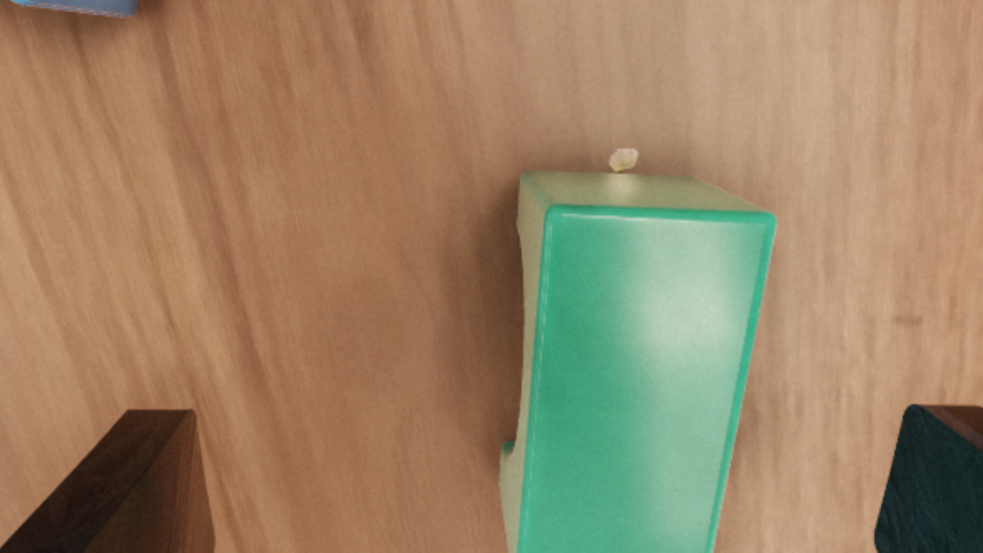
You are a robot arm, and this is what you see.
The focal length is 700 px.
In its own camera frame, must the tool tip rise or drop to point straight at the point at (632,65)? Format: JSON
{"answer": "up"}
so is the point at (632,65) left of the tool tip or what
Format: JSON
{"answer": false}
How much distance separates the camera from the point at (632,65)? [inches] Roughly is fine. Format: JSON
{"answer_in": 4}
